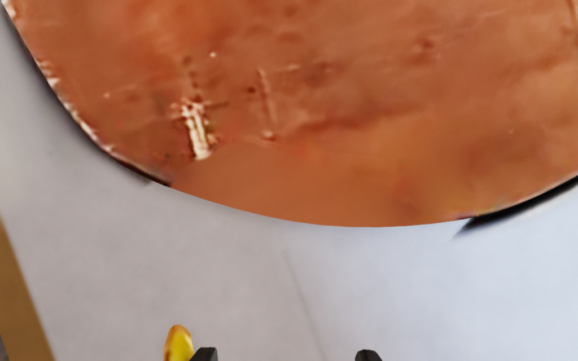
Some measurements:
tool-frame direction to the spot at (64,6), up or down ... Up
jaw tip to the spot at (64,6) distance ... 21.6cm
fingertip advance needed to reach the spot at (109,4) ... 14.1cm
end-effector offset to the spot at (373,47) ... Right: 4.5cm, then up: 8.1cm, then forward: 12.8cm
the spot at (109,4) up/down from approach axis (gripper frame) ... Up: 10.3cm
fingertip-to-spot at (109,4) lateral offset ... Left: 10.3cm
